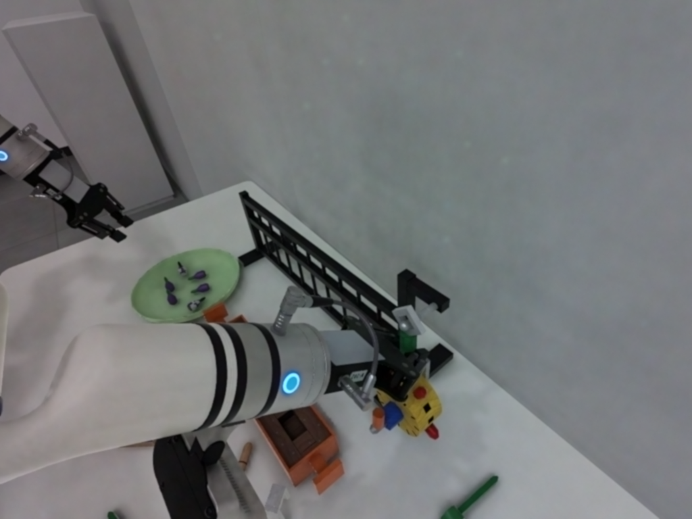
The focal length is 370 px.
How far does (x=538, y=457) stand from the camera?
425mm

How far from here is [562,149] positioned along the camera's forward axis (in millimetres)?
296

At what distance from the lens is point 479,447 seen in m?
0.439

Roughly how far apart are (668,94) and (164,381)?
0.327 metres

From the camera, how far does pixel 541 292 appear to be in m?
0.375

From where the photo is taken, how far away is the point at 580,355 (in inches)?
14.48

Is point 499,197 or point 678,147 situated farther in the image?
point 499,197

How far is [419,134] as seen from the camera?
424mm

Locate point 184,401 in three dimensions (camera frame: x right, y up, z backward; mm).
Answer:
(-76, -67, -176)

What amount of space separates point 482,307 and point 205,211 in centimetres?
73.4

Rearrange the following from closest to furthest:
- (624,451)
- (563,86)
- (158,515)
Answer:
(563,86), (624,451), (158,515)

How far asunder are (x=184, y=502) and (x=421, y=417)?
242mm

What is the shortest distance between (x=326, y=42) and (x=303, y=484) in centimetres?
55.2

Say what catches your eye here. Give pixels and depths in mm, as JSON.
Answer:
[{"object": "trough", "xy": [297, 434], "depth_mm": 450}, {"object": "railing", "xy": [417, 286], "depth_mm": 366}, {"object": "stake", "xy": [452, 511], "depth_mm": 375}]

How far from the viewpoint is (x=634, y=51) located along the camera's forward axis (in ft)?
0.764

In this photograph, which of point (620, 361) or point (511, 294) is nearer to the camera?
point (620, 361)

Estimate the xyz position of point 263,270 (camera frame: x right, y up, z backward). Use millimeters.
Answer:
(-164, -22, -735)

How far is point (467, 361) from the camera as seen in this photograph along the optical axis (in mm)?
530
